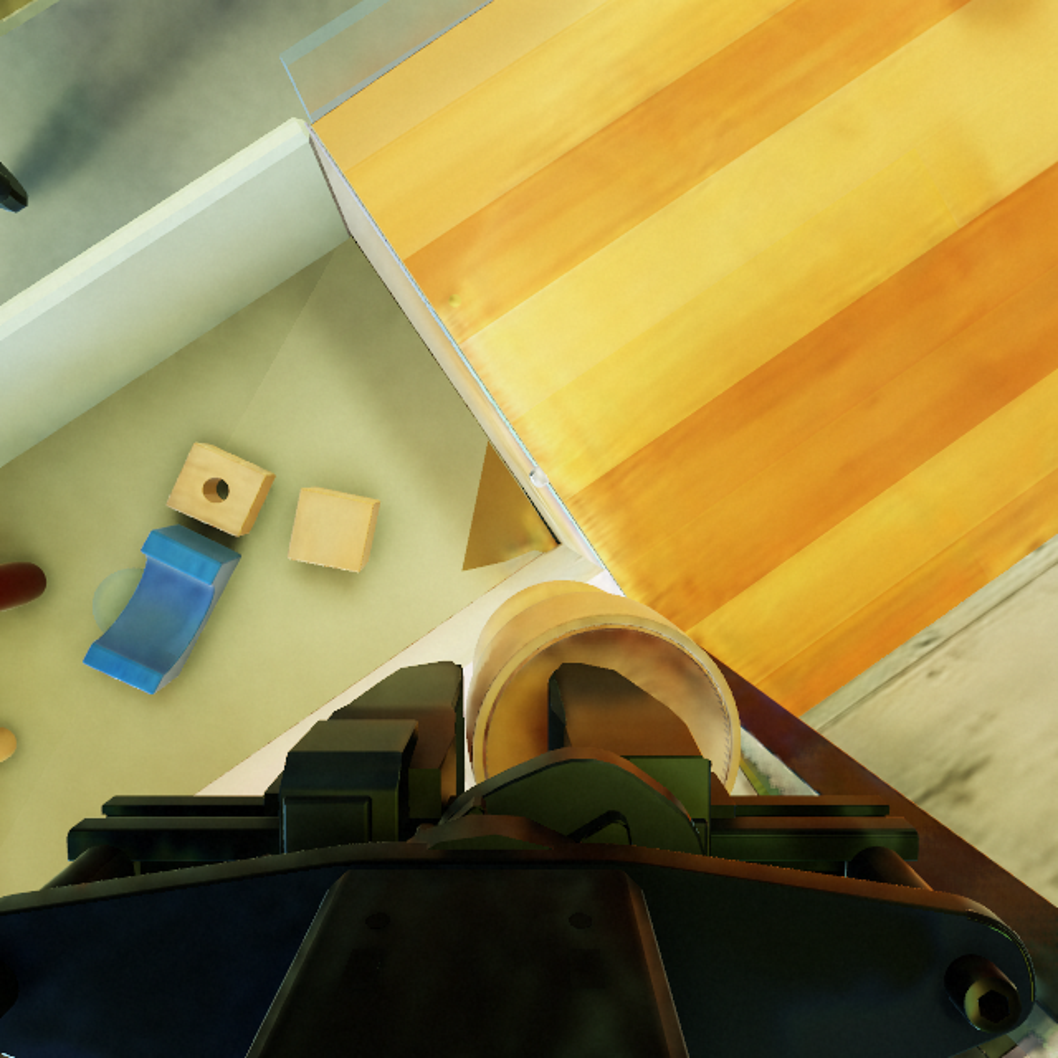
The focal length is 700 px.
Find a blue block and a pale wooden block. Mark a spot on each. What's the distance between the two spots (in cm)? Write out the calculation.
Blue block: at (179, 579), depth ≈ 29.0 cm
Pale wooden block: at (257, 485), depth ≈ 28.8 cm
Offset in the image plane ≈ 5.1 cm
Depth offset = 29.0 - 28.8 = 0.2 cm
Distance = √(offset in the image plane² + depth offset²) = √(5.1² + 0.2²) = 5.1 cm
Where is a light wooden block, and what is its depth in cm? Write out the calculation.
Pixel: (324, 514)
Edge pixels: (294, 521), (373, 537)
Size in the image = √((373 - 294)² + (537 - 521)²) = 81 px
Real size ≈ 3.2 cm
Depth = focal length × real size / size in the image = 700 × 3.2 / 81 = 27.7 cm
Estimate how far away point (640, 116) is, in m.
0.221
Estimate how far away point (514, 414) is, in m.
0.224
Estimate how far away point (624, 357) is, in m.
0.227
